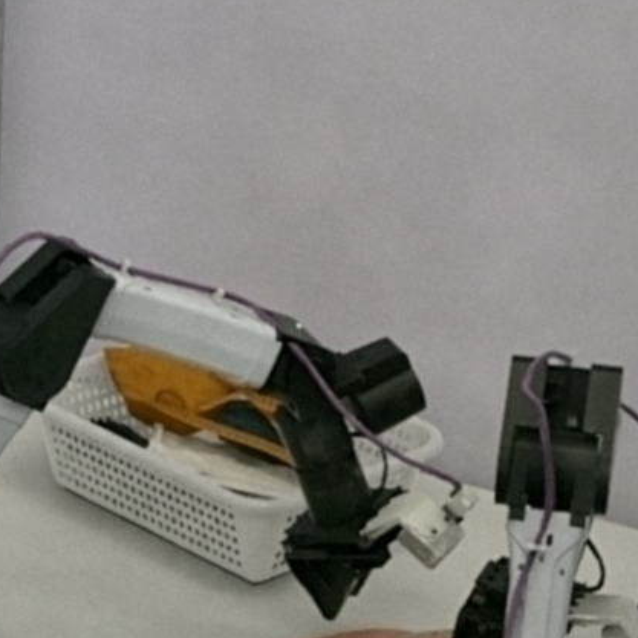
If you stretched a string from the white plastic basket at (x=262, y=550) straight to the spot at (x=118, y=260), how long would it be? 1.5 ft
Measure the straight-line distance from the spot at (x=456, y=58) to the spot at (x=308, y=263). 0.9 ft
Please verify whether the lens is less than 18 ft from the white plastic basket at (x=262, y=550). yes
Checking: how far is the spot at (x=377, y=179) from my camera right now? 14.2 ft
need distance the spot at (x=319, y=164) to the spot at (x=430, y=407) 0.9 ft
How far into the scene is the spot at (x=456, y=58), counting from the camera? 13.9 ft
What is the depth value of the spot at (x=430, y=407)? 14.4 ft
